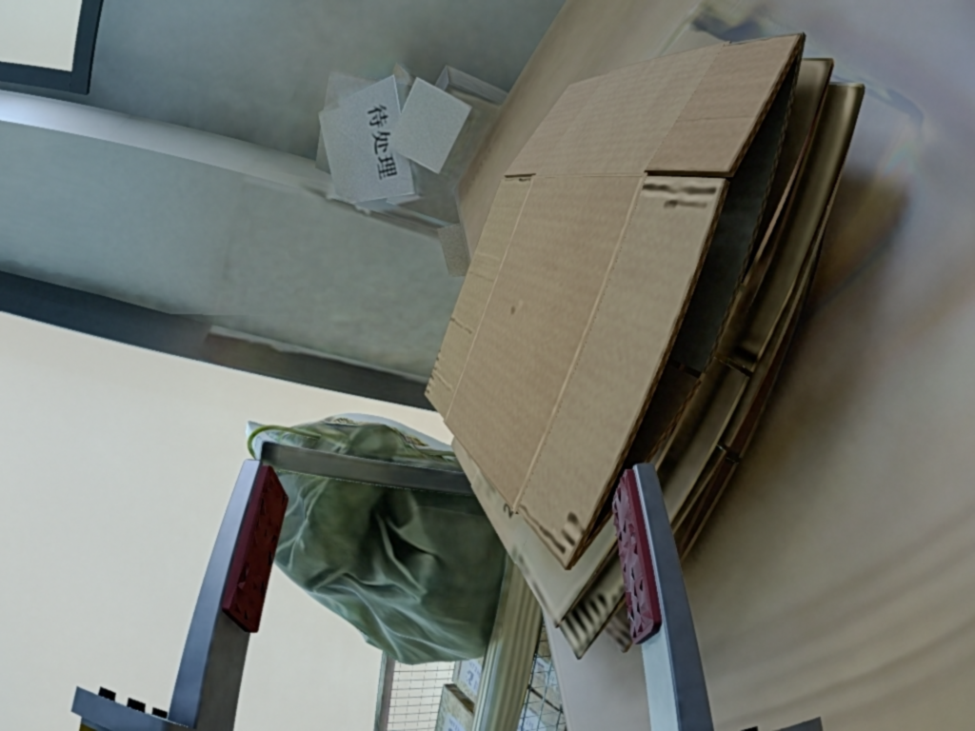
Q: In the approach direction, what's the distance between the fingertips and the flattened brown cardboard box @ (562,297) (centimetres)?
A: 12.1 centimetres.
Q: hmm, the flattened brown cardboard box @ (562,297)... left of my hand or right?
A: Right, as far as I can tell.
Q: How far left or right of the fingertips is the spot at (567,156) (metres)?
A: 0.056 metres to the right, roughly.
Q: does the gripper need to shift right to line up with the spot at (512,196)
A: yes
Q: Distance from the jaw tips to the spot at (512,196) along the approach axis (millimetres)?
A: The spot at (512,196): 224 millimetres.
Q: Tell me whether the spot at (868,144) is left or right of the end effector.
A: Hmm, right.
